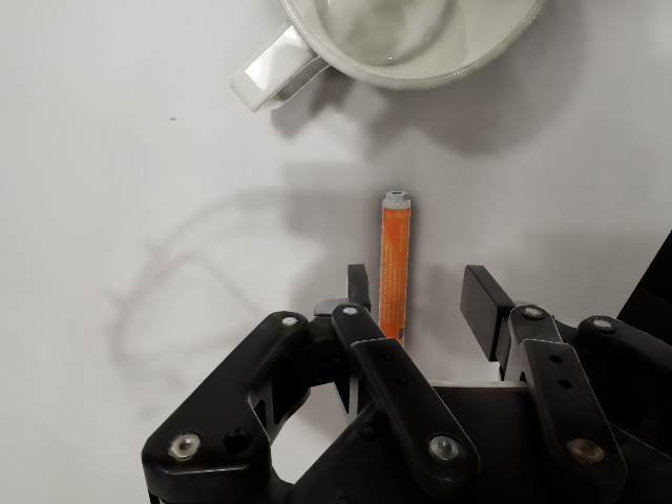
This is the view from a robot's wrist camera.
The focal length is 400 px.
Along the viewing direction, how far away is the orange marker at (390,256)? 235 millimetres
From the camera, how far is the spot at (578,382)? 88 millimetres
The spot at (517,107) vs the spot at (328,400): is the first one nearer the camera? Answer yes or no. yes
Is the distance from the camera to the spot at (21,194) greater than the distance to the spot at (348,20)? Answer yes or no. yes
Tell me if the spot at (167,307) is farther away than the spot at (230,50). Answer yes or no. yes
If you stretched a string from the orange marker at (390,256) straight to the spot at (167,307), how long would it be? 148 millimetres
